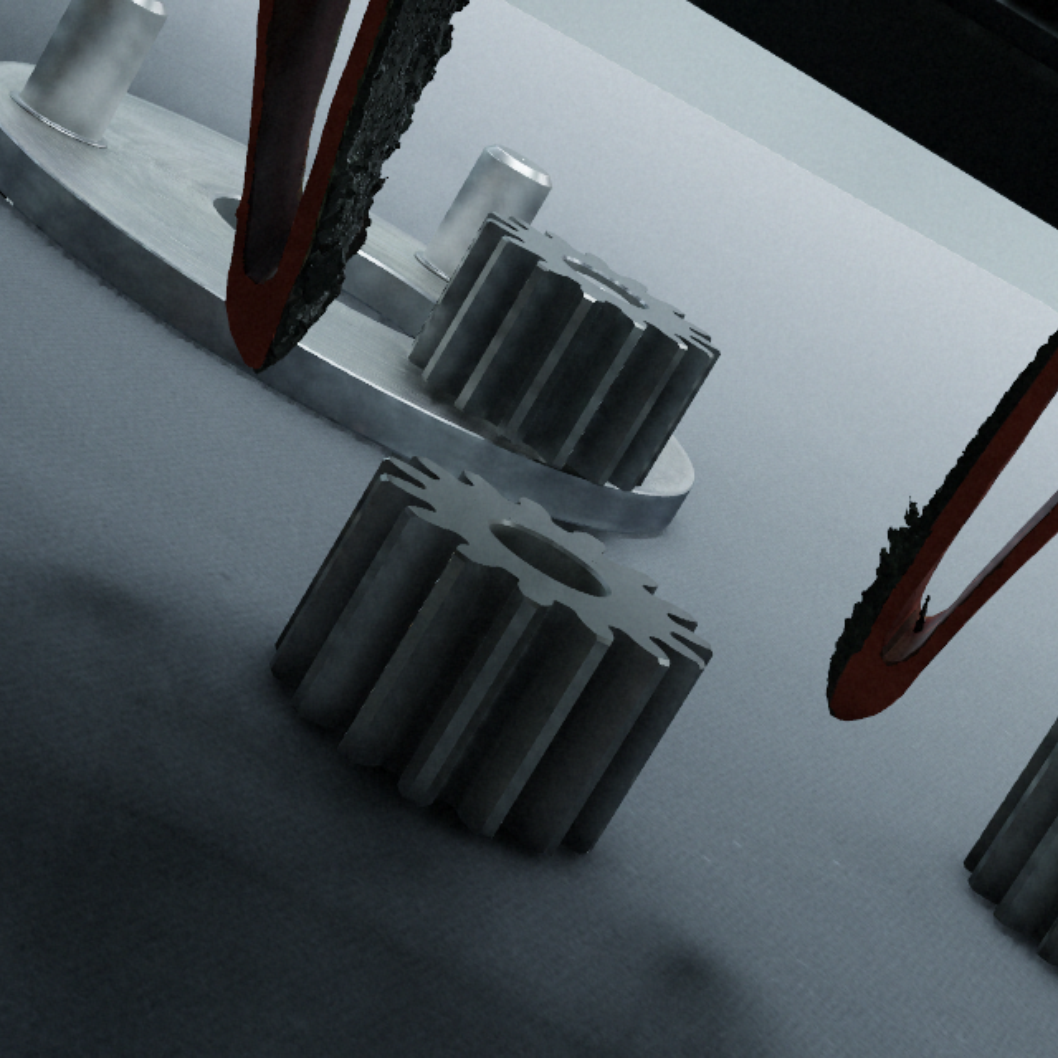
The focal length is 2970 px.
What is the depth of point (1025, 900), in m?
0.393
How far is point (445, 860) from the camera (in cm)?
30.1
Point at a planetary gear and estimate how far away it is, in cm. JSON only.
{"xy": [442, 567], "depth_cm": 31.4}
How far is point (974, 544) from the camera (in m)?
0.661
